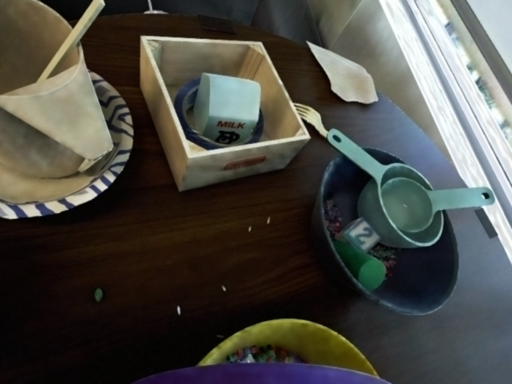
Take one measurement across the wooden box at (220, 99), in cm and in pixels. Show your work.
Real size ≈ 14.6 cm
Opposite edges: (198, 38), (248, 176)
Size in the image = √((248 − 198)² + (176 − 38)²) = 147 px
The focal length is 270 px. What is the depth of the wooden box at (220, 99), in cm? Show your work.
Depth = focal length × real size ÷ size in the image = 270 × 14.6 ÷ 147 = 26.8 cm
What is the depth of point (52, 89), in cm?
15.9
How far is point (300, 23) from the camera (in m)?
1.040
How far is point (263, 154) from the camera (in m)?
0.273
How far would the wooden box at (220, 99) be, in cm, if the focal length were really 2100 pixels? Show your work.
Depth = focal length × real size ÷ size in the image = 2100 × 14.6 ÷ 147 = 208.6 cm
